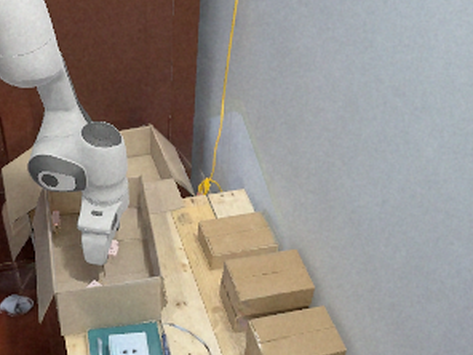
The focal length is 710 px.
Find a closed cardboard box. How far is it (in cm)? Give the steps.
Position in the image: (278, 341)
Endpoints: (252, 353), (338, 334)
Size in pixels = √((338 − 252)² + (353 − 334)²) = 88 px
Real size ≈ 15.2 cm
Depth = focal length × real size / size in pixels = 710 × 15.2 / 88 = 122.6 cm
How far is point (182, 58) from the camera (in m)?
1.689
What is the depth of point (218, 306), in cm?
140.2
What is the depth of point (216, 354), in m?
1.321
